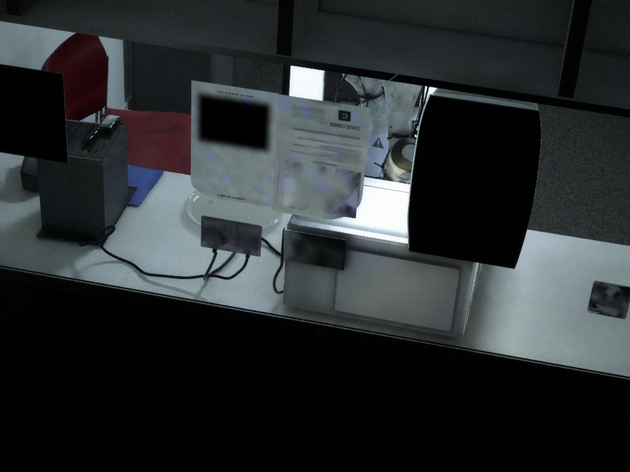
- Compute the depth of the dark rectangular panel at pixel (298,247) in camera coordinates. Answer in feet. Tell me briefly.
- Estimated at 9.5 ft.
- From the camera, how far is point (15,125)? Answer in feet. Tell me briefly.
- Maybe 9.5 ft.
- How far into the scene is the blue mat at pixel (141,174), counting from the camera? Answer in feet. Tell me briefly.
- Roughly 11.6 ft from the viewpoint.
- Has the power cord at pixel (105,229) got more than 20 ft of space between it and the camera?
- No
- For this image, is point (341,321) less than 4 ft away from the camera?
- No
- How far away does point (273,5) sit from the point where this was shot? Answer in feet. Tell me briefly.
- Roughly 9.5 ft from the viewpoint.
